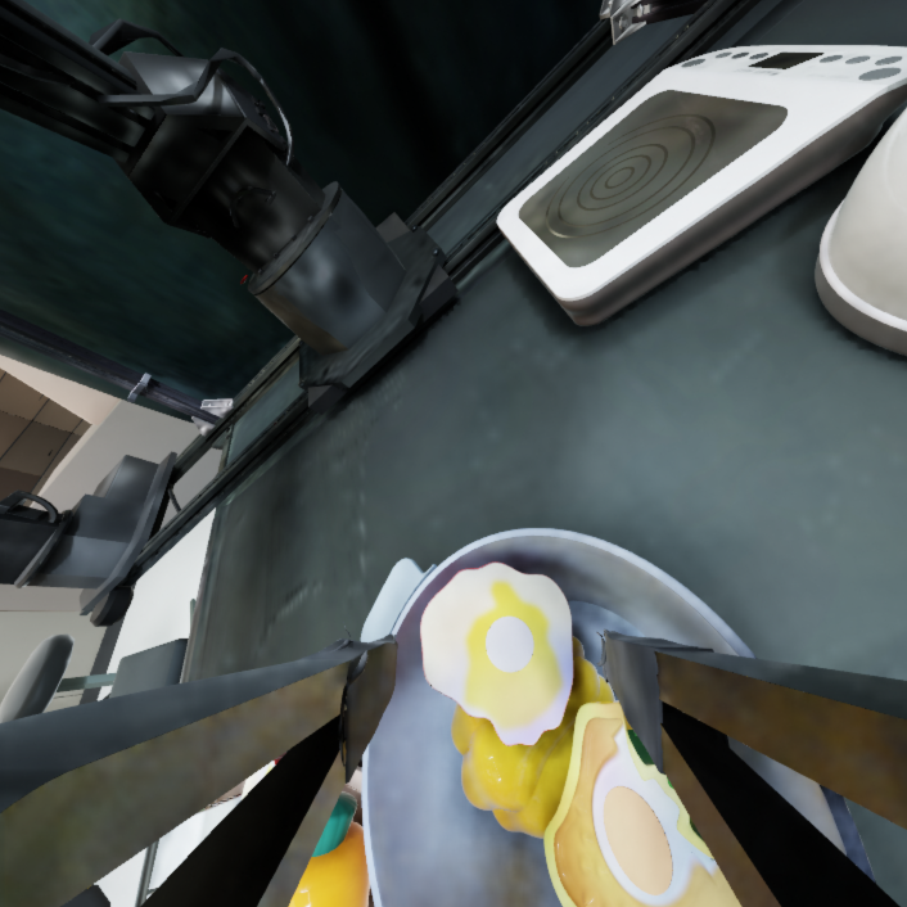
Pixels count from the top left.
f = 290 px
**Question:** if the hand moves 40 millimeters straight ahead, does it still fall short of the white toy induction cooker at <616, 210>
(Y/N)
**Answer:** Y

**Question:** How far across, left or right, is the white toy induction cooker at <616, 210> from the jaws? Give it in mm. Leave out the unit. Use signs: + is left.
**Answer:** -71

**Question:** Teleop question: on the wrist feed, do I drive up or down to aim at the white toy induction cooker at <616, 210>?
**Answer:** up

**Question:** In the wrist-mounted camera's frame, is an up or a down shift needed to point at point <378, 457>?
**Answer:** up

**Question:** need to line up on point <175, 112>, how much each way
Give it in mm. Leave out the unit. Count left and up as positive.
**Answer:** (181, 260)

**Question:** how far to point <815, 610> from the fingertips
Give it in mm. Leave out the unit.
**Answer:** 108

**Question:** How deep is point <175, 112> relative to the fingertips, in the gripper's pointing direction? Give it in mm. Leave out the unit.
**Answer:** 76

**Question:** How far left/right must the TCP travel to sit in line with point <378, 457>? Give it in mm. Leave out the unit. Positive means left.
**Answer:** 98

